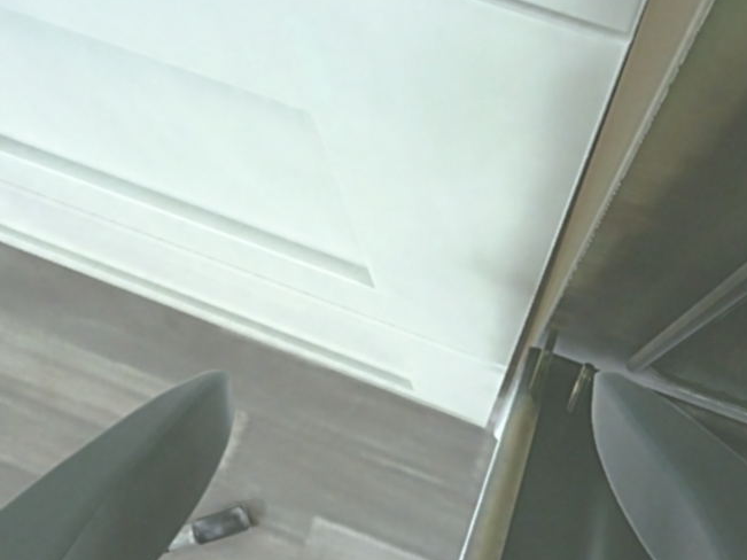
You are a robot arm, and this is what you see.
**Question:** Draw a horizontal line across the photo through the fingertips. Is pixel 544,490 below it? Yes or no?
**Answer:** Yes.

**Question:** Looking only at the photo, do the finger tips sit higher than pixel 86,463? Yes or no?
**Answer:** Yes.

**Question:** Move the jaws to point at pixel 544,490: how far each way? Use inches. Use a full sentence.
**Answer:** To point right at pixel 544,490, I need to shift 2.1 inches to the right and 5.2 inches down.

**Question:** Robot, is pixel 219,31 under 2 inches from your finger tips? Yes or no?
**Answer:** No

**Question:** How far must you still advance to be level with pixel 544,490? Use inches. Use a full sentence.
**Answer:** The fingertips would draw level with pixel 544,490 after a forward move of 6.1 inches.

